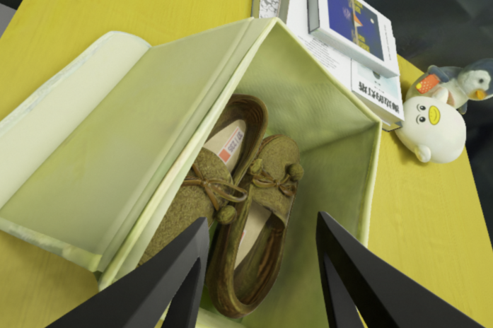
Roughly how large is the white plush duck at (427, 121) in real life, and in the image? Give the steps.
Physical span ~ 18.3 cm
Opposite edges: (413, 96), (449, 162)
Span in the image = sqrt((449 - 413)**2 + (162 - 96)**2) = 75 px
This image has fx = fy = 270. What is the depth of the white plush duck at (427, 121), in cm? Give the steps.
Depth = focal length * physical span / span in the image = 270 * 18.3 / 75 = 65.9 cm
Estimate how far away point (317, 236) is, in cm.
10.6
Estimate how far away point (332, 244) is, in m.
0.08
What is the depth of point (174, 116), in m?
0.22
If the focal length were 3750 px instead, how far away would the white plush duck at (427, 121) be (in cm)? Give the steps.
Depth = focal length * physical span / span in the image = 3750 * 18.3 / 75 = 915.0 cm
